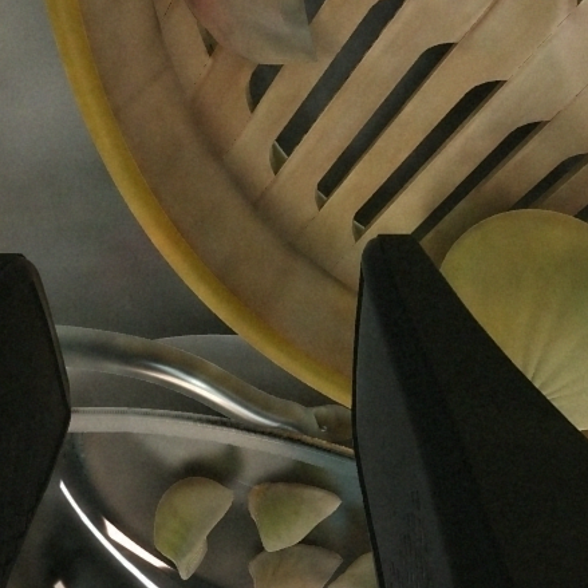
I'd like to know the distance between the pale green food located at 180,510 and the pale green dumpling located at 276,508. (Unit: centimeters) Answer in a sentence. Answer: The vector from the pale green food located at 180,510 to the pale green dumpling located at 276,508 has a length of 4.6cm.
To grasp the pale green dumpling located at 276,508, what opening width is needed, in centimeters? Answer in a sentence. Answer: The pale green dumpling located at 276,508 has a width of 2.3cm.
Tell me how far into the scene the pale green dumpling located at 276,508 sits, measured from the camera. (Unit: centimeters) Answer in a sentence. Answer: The camera is separated from the pale green dumpling located at 276,508 by 28.5cm.
